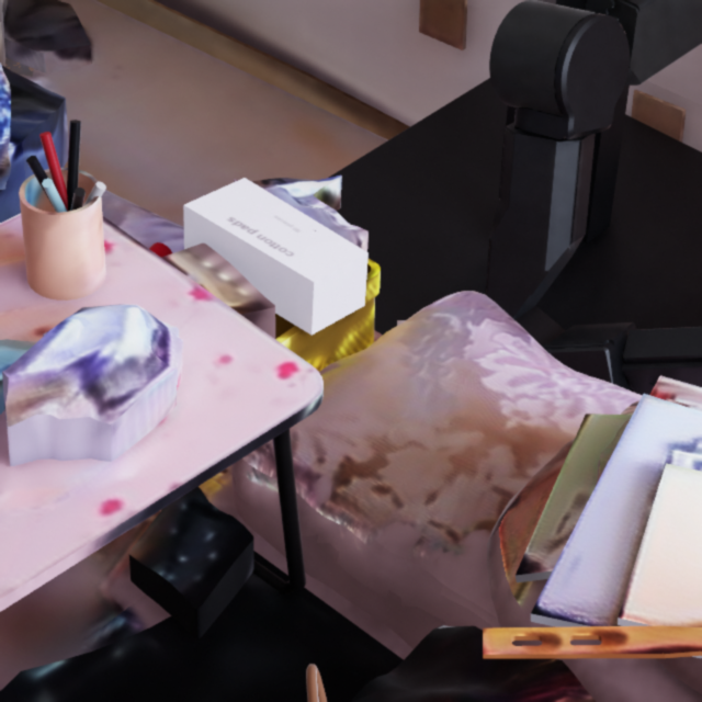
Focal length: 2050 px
Q: i need the depth for pixel (556, 578)
[m] Roughly is fine.
A: 1.6
Q: From where this photo was taken, how far away is the tan pen cup at (59, 205)? [m] Roughly is fine.
A: 1.8
Q: what is distance of pixel (527, 429) to the camera
[m] Roughly is fine.
A: 2.0
Q: How far into the scene is the purple white container at (86, 406), counting from the camera? [m] Roughly is fine.
A: 1.7
Q: I'm wondering how far the tan pen cup at (59, 205) is from the purple white container at (86, 406). [m] Roughly is fine.
A: 0.2
Q: Depth estimate for pixel (446, 256), please. [m] Roughly is fine.
A: 2.7
